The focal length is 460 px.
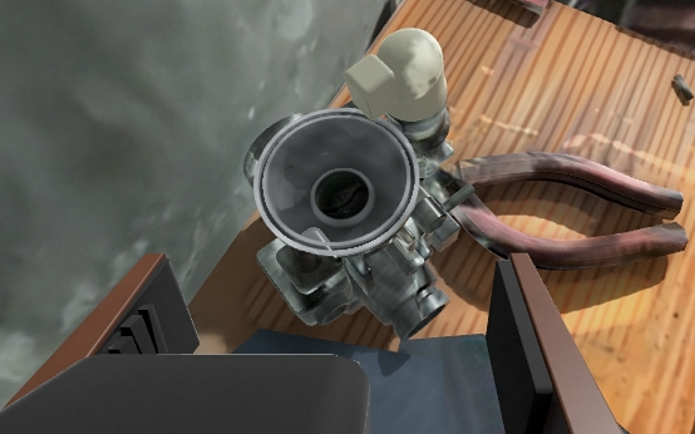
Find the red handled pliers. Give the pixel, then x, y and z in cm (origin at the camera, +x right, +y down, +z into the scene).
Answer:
[488, 173], at (6.5, -2.0, 20.6)

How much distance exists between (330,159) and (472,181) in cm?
7.6

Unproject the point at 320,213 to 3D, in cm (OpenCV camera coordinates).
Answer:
(-0.8, -0.1, 15.6)

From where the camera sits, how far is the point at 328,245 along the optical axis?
13.7 cm

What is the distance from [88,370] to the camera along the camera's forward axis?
3.5 centimetres

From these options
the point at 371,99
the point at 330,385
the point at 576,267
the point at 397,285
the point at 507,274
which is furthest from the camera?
the point at 576,267

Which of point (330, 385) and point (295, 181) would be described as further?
point (295, 181)

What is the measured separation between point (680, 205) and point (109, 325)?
217 millimetres

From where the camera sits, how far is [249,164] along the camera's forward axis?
191mm

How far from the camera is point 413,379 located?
0.551 ft

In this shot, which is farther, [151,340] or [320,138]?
[320,138]

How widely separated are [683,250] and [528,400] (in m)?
0.163

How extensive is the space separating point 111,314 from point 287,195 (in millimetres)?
77

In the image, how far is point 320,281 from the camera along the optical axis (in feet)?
0.444

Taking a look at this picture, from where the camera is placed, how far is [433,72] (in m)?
0.135

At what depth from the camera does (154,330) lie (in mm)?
98

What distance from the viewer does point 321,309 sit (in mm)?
160

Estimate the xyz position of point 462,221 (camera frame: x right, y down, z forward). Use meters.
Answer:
(0.052, 0.002, 0.200)
